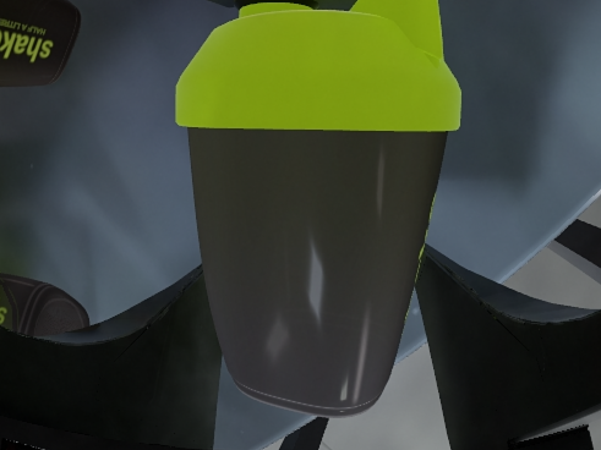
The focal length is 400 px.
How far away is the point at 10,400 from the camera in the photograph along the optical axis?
42 mm

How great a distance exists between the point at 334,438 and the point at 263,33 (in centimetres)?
135.4

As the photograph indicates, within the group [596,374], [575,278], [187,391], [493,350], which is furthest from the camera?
[575,278]

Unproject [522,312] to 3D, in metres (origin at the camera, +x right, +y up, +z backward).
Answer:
(0.044, -0.018, -0.070)

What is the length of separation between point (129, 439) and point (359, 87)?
88 millimetres

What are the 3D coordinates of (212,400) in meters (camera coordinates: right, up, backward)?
(-0.030, -0.058, -0.122)

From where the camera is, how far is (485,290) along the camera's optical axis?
8.9cm

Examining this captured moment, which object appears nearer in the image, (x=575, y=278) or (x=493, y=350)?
(x=493, y=350)

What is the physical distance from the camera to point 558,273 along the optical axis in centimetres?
93.8

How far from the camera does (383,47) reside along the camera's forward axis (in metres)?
0.083

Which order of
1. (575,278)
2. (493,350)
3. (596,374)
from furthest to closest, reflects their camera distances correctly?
(575,278) > (493,350) > (596,374)

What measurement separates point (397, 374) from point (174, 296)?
113.7 cm

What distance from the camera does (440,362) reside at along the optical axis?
11.7cm

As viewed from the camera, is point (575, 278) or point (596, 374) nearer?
point (596, 374)

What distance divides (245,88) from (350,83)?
22 millimetres

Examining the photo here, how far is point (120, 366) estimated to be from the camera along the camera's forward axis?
0.237 ft

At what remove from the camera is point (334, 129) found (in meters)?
0.082

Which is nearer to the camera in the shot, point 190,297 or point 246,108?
point 246,108

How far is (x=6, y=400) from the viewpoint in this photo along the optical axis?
0.134ft

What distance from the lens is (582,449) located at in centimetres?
6.1

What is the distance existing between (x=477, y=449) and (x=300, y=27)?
0.366 ft

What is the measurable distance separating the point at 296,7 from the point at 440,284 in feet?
0.305

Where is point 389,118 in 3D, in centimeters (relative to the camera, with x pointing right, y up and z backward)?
(1.9, 2.3, -8.3)
